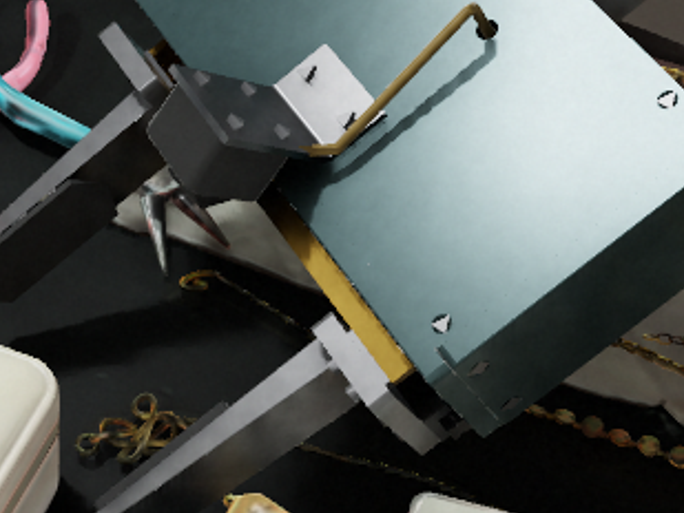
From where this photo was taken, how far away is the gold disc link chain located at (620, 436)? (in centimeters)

45.0

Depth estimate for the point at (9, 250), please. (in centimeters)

41.7

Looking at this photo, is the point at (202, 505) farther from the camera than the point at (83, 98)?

Nope.

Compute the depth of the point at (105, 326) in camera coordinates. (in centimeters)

45.6

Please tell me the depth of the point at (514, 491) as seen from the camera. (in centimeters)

43.7

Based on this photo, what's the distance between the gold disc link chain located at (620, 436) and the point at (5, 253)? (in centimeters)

18.0

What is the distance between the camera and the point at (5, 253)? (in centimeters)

41.7

